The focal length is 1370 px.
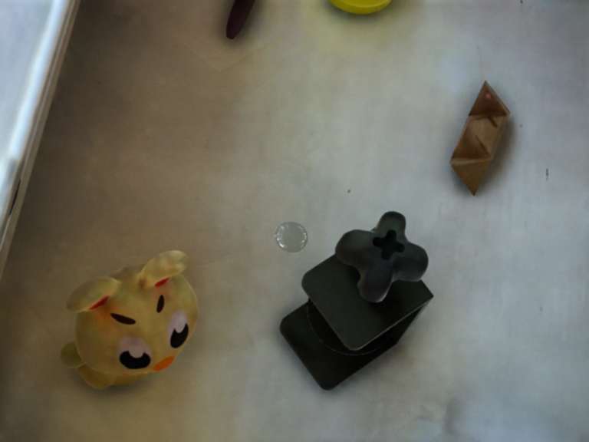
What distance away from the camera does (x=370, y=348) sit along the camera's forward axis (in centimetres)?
70.4

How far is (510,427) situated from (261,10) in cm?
28.9

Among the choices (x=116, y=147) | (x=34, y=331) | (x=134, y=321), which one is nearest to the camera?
(x=134, y=321)

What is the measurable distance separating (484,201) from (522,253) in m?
0.04

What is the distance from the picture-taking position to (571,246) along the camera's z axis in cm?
79.4

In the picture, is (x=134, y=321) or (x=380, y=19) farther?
(x=380, y=19)

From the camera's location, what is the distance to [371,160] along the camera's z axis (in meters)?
0.80

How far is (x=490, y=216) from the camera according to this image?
79.4cm

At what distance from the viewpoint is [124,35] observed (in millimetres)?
804

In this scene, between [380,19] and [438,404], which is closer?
[438,404]

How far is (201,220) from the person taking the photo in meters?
0.76

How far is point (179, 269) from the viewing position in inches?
23.65

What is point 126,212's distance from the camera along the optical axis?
29.84 inches

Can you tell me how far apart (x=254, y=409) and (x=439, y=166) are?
18.7 cm

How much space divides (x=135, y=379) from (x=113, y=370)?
0.07 m

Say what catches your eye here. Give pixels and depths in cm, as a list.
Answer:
- black clamp [387,273]: 63.0 cm
- yellow rabbit toy [140,327]: 63.1 cm
- glass drop [287,235]: 75.9 cm

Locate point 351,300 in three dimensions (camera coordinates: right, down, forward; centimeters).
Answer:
(2.8, 3.9, 67.9)

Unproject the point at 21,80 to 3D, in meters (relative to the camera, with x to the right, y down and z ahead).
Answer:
(-0.091, -0.047, 0.457)
